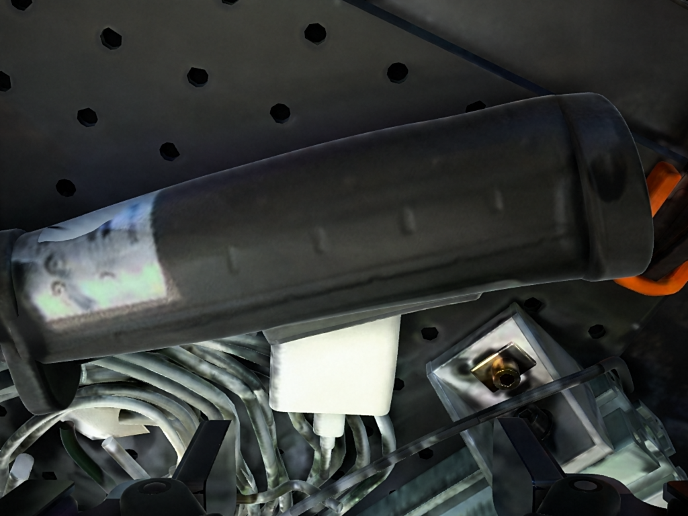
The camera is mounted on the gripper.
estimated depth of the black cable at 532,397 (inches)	9.4
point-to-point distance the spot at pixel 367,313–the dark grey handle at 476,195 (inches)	1.8
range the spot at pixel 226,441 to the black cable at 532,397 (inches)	4.2
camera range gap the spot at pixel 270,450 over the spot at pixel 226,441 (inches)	4.3
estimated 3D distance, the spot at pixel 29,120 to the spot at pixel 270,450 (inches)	5.4
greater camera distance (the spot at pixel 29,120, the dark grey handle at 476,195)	spot at pixel 29,120
